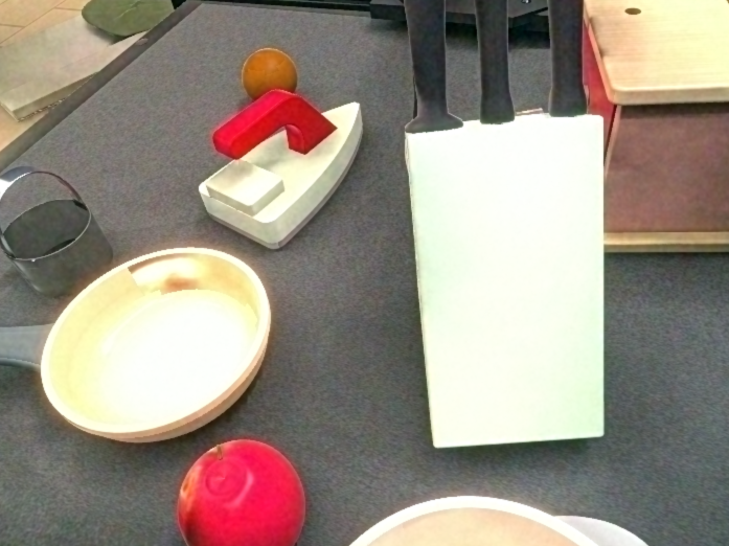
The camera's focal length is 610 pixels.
Let me know the depth of the silver metal container at <74, 268>. 37.2 cm
Let me know the depth of the point at <521, 57>. 51.2 cm
Let me know the depth of the point at <689, 266>. 34.1 cm
Let me know the depth of the kitchen utensil at <431, 95>. 23.0 cm
Let me know the depth of the cream toy pan at <204, 347>. 33.8 cm
